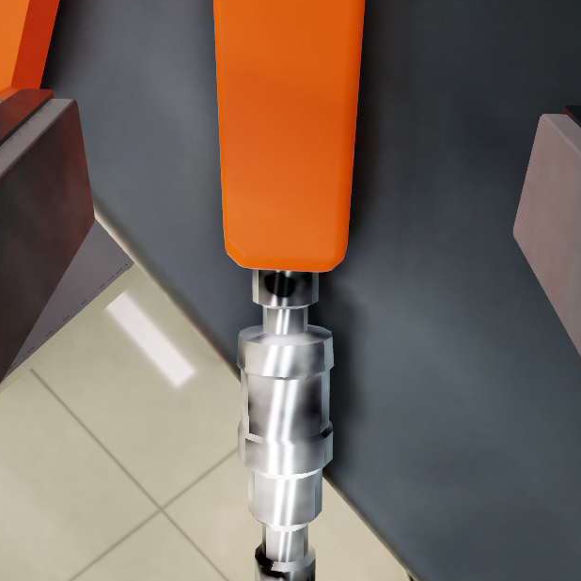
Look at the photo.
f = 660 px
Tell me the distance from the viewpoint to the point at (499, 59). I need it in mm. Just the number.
134
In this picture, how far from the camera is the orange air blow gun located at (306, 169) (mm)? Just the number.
118
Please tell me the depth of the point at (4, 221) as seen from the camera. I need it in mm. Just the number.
63
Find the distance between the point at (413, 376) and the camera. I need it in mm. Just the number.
146
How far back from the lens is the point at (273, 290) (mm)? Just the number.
126
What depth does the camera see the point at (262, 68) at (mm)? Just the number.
115
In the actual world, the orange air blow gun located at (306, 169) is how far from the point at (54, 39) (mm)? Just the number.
61
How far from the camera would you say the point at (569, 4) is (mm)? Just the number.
132
